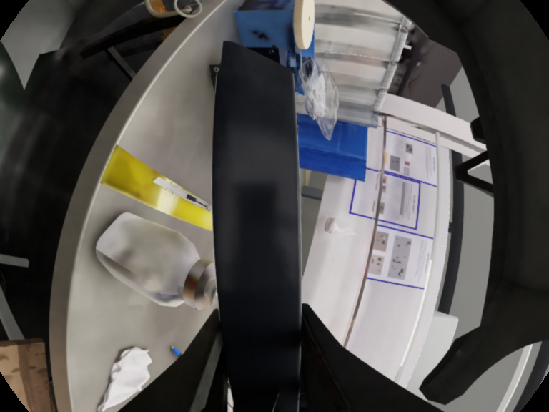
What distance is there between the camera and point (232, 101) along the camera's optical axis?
0.072 meters

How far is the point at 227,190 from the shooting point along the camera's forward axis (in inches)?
2.80

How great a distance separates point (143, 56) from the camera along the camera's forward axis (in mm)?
722

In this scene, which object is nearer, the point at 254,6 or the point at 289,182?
the point at 289,182

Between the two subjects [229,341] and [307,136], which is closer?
[229,341]

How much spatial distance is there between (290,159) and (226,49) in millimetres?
54

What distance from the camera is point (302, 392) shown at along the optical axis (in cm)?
8.3

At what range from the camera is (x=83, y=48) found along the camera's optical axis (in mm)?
428

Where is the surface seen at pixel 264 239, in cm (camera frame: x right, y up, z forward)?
(-0.3, -1.1, 7.2)

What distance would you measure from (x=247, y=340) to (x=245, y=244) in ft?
0.121

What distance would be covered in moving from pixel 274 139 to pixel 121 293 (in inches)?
9.29

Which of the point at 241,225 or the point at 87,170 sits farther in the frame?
the point at 87,170

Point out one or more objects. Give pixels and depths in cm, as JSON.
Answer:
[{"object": "white cloth", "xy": [131, 363], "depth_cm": 19.0}, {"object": "clear plastic bag", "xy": [323, 99], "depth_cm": 34.6}, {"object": "cream polishing disc", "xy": [301, 32], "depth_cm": 22.0}]

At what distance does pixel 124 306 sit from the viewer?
194 millimetres

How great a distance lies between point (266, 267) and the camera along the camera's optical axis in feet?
0.236

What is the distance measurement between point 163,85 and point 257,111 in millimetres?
183

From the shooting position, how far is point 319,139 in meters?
0.799

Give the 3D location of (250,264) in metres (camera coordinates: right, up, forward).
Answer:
(-0.008, -0.019, 0.071)
